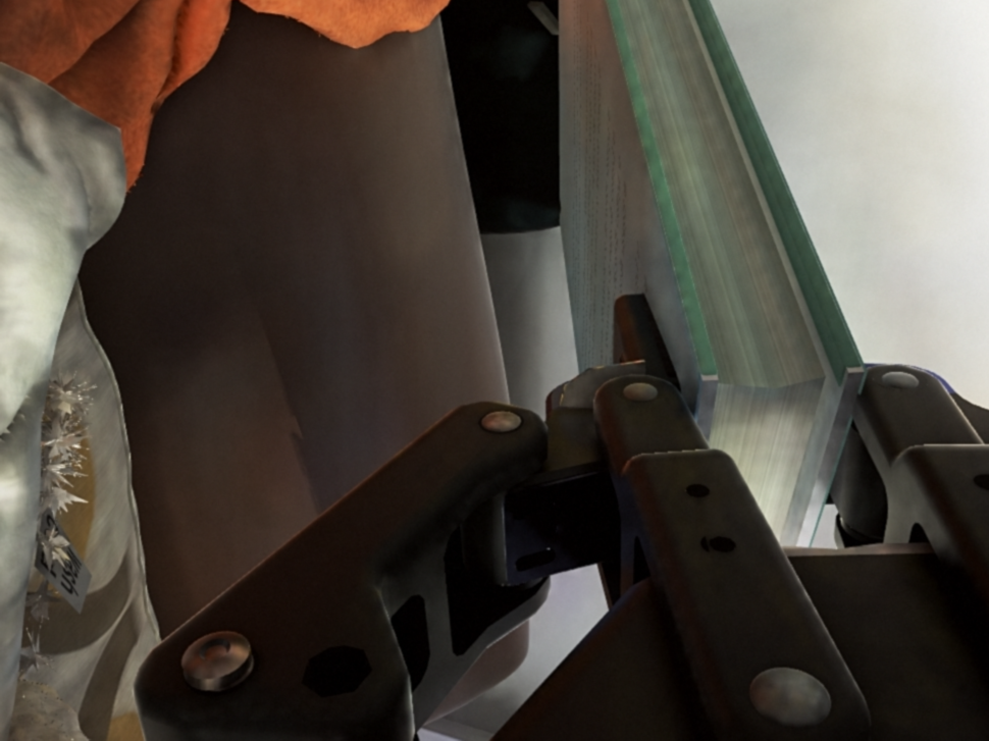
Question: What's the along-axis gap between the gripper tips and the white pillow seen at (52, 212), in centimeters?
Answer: 3.9 cm

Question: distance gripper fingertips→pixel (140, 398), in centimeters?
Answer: 31.3 cm

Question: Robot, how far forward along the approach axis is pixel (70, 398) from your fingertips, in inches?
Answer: 1.7 in

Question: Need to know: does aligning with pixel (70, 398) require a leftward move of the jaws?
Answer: yep

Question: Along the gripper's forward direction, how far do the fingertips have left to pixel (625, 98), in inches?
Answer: 0.8 in

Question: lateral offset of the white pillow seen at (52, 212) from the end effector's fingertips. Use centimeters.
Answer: left by 13.2 cm

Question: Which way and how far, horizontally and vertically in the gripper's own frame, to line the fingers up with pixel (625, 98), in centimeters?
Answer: left by 1.4 cm; up by 3.9 cm

